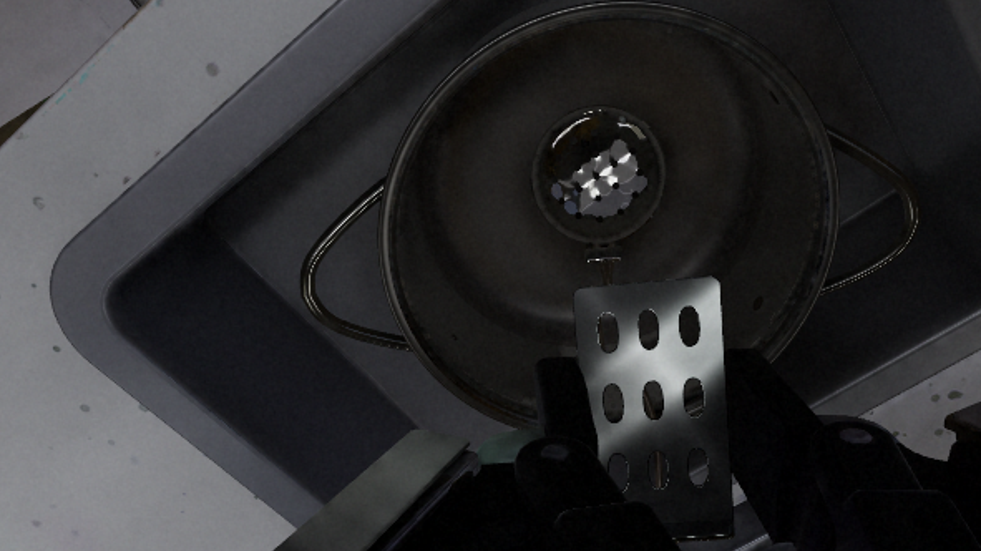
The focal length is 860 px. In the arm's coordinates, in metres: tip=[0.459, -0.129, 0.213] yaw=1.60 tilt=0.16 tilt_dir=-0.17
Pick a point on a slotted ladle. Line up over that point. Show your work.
Slotted ladle: pixel (616, 226)
Where the gripper would land: (585, 162)
Offset right in the image ≈ 0.009 m
Offset up in the image ≈ -0.018 m
Image right, in the arm's axes = (cos(yaw), sin(yaw)) = (cos(1.60), sin(1.60)) = (-0.029, 1.000)
Image up, in the arm's axes = (-sin(yaw), cos(yaw)) = (-1.000, -0.029)
Move = offset right × image right + offset up × image up = 0.009 × (-0.029, 1.000) + (-0.018) × (-1.000, -0.029) = (0.018, 0.010) m
Goal = tip + move = (0.459, -0.129) + (0.018, 0.010) = (0.477, -0.119) m
Distance to move = √(0.018² + 0.010²) = 0.021 m
Lined up before the move (within 0.02 m)? 0.021 ≥ 0.02, so no
